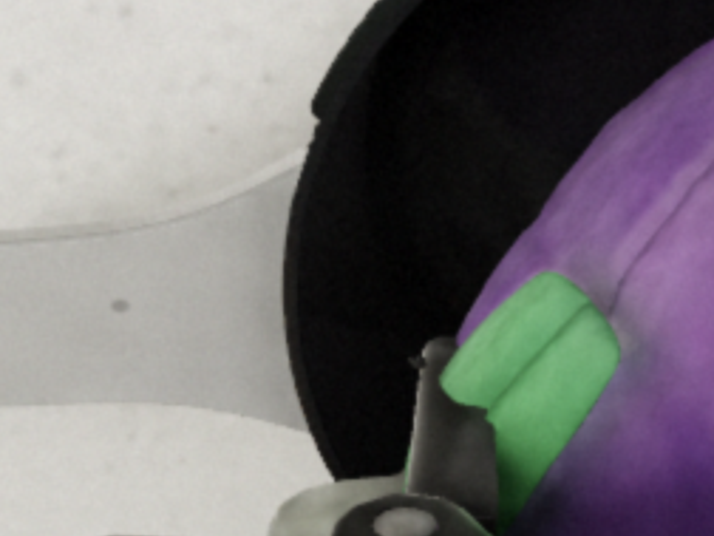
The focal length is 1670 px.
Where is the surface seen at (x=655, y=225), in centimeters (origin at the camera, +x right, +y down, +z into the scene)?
(2.6, -0.4, 14.7)

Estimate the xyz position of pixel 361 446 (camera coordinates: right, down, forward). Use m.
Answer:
(0.001, 0.025, 0.232)

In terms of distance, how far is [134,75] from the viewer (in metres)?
0.287

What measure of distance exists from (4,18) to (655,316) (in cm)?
17.3

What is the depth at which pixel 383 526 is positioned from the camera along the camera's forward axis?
12.4 centimetres

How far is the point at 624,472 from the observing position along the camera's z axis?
0.140 meters

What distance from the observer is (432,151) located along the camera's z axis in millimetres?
286

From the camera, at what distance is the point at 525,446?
0.471ft

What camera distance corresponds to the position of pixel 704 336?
5.43 inches

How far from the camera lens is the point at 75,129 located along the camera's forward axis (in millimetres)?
291

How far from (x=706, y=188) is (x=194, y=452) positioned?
0.182m

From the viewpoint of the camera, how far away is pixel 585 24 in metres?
0.276

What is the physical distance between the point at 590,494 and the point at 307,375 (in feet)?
0.265

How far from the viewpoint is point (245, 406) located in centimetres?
22.8

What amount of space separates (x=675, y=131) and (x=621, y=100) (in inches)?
5.21

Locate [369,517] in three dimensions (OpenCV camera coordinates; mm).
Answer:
(1, 19, 126)
